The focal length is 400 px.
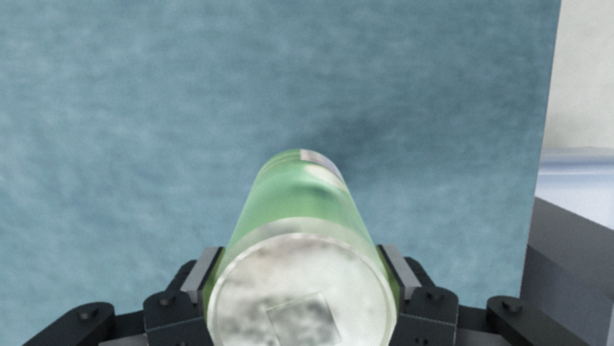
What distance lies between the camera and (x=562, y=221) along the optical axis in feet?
1.79

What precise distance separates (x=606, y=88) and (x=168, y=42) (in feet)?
3.81

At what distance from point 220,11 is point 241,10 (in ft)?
0.05

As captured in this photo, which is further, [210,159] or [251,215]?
[210,159]

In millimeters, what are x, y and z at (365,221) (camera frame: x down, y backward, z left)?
(38, -314, -46)

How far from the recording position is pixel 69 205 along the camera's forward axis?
30.8 cm

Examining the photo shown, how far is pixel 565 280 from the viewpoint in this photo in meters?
0.39

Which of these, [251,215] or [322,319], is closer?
[322,319]

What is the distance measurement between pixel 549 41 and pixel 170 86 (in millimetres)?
276

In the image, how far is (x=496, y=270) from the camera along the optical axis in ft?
1.06

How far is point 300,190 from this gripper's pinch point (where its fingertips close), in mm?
31

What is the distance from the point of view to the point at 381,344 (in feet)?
0.40

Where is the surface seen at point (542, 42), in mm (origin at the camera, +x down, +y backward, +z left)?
(-94, -290, -170)

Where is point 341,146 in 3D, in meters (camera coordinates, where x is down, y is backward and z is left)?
(-0.020, -0.303, -0.026)

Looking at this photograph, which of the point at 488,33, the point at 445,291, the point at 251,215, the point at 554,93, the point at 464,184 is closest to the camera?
the point at 445,291

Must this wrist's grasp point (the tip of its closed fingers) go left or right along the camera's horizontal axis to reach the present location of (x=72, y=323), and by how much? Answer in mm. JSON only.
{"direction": "left", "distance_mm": 55}

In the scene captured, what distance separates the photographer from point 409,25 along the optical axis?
11.29 inches

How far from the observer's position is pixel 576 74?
3.386 ft

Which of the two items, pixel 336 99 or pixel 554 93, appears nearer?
pixel 336 99

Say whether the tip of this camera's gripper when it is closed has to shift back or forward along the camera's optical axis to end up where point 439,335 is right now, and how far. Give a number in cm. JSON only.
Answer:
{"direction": "back", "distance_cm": 6.9}

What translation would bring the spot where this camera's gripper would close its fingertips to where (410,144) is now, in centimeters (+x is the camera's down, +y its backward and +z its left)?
(-5.9, -15.1, -8.0)

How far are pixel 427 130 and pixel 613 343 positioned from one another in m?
0.25

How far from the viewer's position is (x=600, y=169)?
2.528 feet

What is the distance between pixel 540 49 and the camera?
0.29 meters

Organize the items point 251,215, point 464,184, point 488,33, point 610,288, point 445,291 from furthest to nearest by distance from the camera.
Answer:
point 610,288 → point 464,184 → point 488,33 → point 251,215 → point 445,291

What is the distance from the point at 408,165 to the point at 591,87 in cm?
100.8

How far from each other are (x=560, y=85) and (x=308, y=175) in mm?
1100
